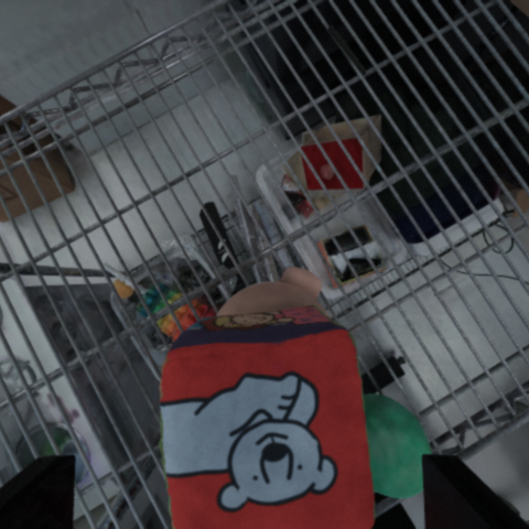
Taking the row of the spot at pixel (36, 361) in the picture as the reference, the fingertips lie below it.
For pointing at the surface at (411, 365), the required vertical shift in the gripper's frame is down.
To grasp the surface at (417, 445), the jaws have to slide right.
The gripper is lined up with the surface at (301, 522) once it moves 1.7 cm right and 3.9 cm down.
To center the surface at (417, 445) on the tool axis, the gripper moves 11.3 cm right and 6.9 cm down.
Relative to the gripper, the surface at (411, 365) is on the right.
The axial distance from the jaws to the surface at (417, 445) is 9.6 cm.
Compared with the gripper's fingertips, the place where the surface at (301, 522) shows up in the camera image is lower.
